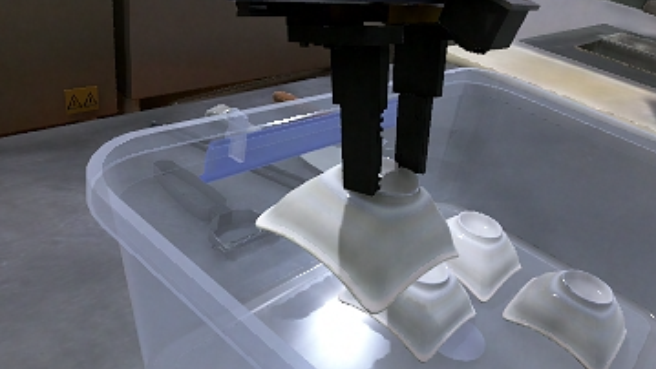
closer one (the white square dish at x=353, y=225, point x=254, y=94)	the white square dish at x=353, y=225
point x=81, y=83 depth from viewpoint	74.8 in
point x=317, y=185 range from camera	9.4 in
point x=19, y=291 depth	12.9 in
